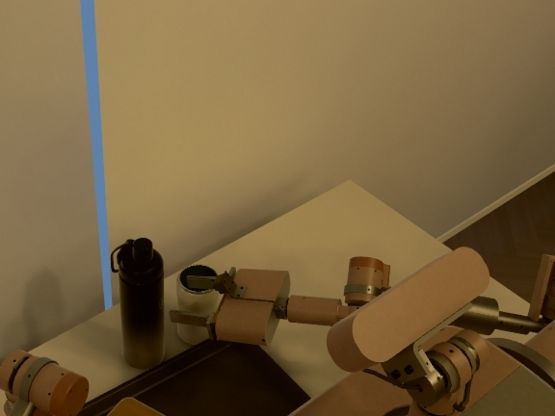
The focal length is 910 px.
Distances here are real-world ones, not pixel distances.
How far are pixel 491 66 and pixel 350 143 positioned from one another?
1.783ft

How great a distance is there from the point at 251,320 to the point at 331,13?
74.3 centimetres

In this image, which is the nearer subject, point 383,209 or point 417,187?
point 383,209

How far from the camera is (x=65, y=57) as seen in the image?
1446 millimetres

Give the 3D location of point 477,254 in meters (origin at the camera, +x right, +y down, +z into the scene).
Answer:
(0.170, 0.040, 0.773)

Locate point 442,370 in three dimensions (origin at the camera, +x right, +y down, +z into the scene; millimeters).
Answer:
(132, 129, 725)

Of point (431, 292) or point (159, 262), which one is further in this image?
point (159, 262)

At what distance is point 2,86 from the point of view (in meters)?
1.384

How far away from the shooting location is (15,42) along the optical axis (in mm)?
1362

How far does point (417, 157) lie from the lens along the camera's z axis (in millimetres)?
2427

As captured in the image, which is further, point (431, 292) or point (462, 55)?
point (462, 55)

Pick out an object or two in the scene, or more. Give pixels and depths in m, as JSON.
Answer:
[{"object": "bottle", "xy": [140, 299], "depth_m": 1.464}]

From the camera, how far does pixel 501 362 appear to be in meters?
0.893

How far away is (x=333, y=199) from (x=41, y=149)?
0.704 m

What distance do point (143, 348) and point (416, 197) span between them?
1.215 meters

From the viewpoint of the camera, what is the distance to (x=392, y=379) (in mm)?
729

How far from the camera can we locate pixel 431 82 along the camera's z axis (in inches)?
89.25

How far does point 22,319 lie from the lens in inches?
66.16
